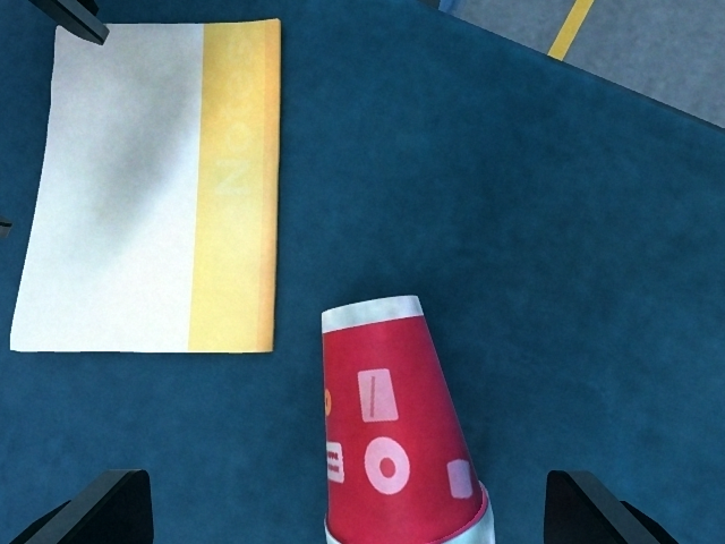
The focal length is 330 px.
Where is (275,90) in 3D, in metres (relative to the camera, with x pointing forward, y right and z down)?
(0.207, -0.054, -0.114)

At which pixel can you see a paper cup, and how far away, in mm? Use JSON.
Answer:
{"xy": [401, 441], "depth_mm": 134}

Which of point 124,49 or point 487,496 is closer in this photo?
point 487,496

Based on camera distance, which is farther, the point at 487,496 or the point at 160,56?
the point at 160,56

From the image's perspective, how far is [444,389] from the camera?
0.155m

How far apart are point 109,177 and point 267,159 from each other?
10.0cm

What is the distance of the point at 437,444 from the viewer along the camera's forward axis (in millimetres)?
138

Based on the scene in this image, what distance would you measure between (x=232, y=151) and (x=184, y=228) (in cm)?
5.7

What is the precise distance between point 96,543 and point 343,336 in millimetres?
104

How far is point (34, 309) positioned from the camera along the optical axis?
7.59 inches

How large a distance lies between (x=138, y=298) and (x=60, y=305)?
1.72 inches

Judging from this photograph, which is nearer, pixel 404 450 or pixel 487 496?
pixel 404 450

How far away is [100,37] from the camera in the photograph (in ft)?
0.457

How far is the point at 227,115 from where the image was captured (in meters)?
0.208

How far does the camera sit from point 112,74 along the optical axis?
0.211 metres

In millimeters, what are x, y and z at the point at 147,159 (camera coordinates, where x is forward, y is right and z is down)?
(207, -135, -71)

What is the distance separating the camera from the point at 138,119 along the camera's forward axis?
0.209m

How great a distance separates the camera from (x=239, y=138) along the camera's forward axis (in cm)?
20.7
